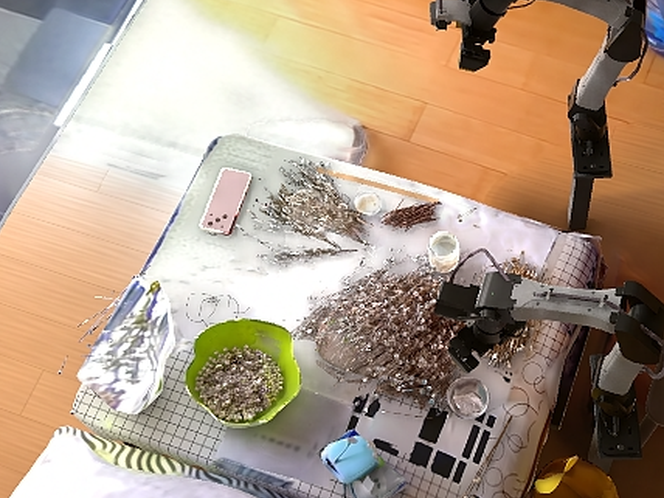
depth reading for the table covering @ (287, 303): 2.40 metres
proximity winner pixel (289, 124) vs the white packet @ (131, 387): The white packet @ (131, 387)
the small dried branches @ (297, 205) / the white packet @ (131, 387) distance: 0.54 metres
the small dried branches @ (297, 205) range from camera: 2.49 metres
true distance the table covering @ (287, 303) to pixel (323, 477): 0.38 metres
